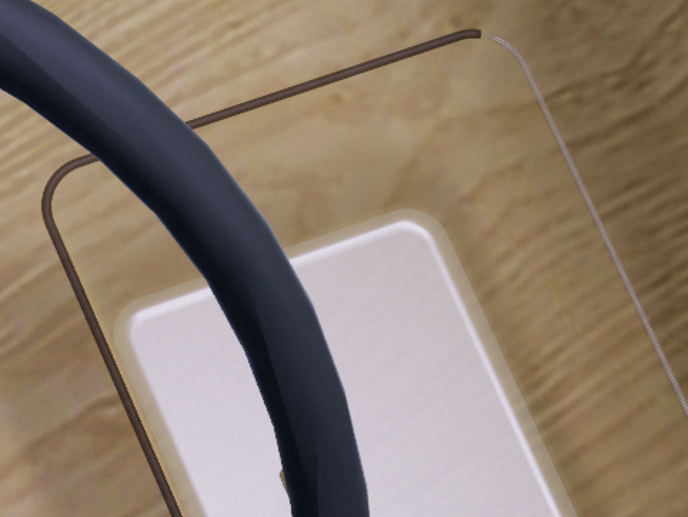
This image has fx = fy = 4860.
### Find the depth of the spot at (104, 144). Use cm.
52.1 centimetres

### the depth at the spot at (303, 322) in cm?
53.6 centimetres

### From the camera, how far is the spot at (199, 140) in cm?
52.6 centimetres

### Give me the range from the camera to the spot at (284, 277). Use cm.
53.4 centimetres

